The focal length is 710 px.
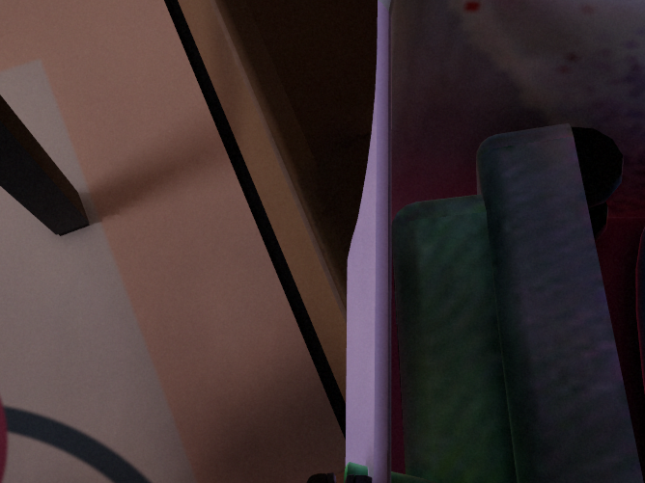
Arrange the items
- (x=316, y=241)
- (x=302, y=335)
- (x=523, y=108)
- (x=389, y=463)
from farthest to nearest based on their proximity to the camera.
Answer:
1. (x=302, y=335)
2. (x=316, y=241)
3. (x=523, y=108)
4. (x=389, y=463)

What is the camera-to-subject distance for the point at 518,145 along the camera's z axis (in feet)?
0.39

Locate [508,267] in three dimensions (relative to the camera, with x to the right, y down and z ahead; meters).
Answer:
(0.029, 0.004, 0.111)

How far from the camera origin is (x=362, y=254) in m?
0.14

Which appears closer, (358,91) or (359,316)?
(359,316)

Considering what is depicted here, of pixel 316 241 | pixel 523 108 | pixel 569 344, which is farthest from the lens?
pixel 316 241

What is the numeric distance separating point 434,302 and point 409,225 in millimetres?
14

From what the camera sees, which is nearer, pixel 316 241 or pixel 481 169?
pixel 481 169

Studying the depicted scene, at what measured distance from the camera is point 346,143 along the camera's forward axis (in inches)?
15.67

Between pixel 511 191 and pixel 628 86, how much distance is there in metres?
0.03

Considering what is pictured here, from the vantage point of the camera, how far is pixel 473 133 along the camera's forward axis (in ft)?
0.47

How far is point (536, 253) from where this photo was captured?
4.37 inches

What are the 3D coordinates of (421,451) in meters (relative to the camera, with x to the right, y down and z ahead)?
(0.015, 0.032, 0.108)

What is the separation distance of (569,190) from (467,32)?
30 mm

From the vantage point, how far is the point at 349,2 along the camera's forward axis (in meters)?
0.42

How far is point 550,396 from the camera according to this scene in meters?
0.10

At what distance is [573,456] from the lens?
3.86 inches

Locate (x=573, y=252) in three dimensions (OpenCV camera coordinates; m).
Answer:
(0.038, 0.002, 0.110)

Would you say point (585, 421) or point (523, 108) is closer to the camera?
point (585, 421)

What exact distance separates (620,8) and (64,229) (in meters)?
0.84

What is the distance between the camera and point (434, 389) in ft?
0.36

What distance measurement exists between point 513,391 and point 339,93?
31.8 centimetres

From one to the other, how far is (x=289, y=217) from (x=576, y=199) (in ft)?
1.97
